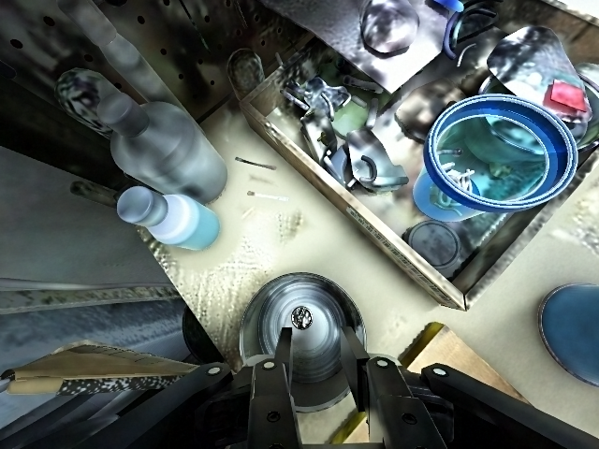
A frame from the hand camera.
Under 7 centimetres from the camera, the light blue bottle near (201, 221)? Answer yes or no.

no

